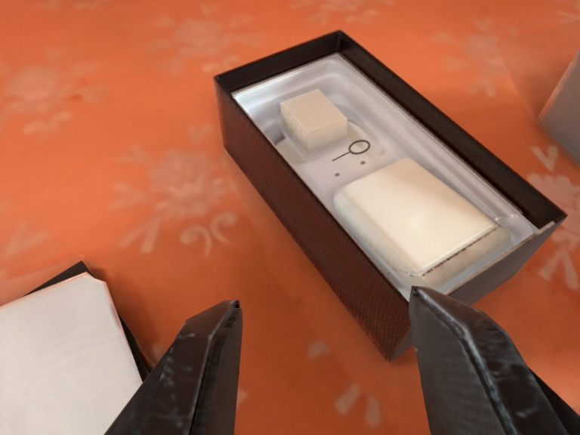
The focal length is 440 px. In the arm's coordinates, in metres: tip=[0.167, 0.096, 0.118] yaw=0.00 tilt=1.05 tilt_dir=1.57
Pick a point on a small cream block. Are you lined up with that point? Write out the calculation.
Small cream block: pixel (328, 124)
Spot straight below the gripper: (304, 421)
Offset right in the image ≈ 0.014 m
Offset up in the image ≈ 0.156 m
Image right, in the arm's axes = (cos(yaw), sin(yaw)) = (cos(0.00), sin(0.00)) = (1.000, 0.000)
Image up, in the arm's axes = (-sin(yaw), cos(yaw)) = (0.000, 1.000)
Move = offset right × image right + offset up × image up = 0.014 × (1.000, 0.000) + 0.156 × (0.000, 1.000) = (0.014, 0.156) m
Target = tip + move = (0.167, 0.096) + (0.014, 0.156) = (0.181, 0.252) m
Distance to move = √(0.014² + 0.156²) = 0.157 m
Lined up (within 0.02 m)? 0.157 ≥ 0.02, so no
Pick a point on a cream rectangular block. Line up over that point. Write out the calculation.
Cream rectangular block: pixel (406, 192)
Spot straight below the gripper: (304, 421)
Offset right in the image ≈ 0.053 m
Offset up in the image ≈ 0.105 m
Image right, in the arm's axes = (cos(yaw), sin(yaw)) = (cos(0.00), sin(0.00)) = (1.000, 0.000)
Image up, in the arm's axes = (-sin(yaw), cos(yaw)) = (0.000, 1.000)
Move = offset right × image right + offset up × image up = 0.053 × (1.000, 0.000) + 0.105 × (0.000, 1.000) = (0.053, 0.105) m
Target = tip + move = (0.167, 0.096) + (0.053, 0.105) = (0.220, 0.201) m
Distance to move = √(0.053² + 0.105²) = 0.118 m
Lined up to begin with (within 0.02 m)? 0.118 ≥ 0.02, so no
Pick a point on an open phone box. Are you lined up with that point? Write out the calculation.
Open phone box: pixel (334, 242)
Spot straight below the gripper: (304, 421)
Offset right in the image ≈ 0.013 m
Offset up in the image ≈ 0.073 m
Image right, in the arm's axes = (cos(yaw), sin(yaw)) = (cos(0.00), sin(0.00)) = (1.000, 0.000)
Image up, in the arm's axes = (-sin(yaw), cos(yaw)) = (0.000, 1.000)
Move = offset right × image right + offset up × image up = 0.013 × (1.000, 0.000) + 0.073 × (0.000, 1.000) = (0.013, 0.073) m
Target = tip + move = (0.167, 0.096) + (0.013, 0.073) = (0.180, 0.169) m
Distance to move = √(0.013² + 0.073²) = 0.074 m
Lined up (within 0.02 m)? 0.074 ≥ 0.02, so no
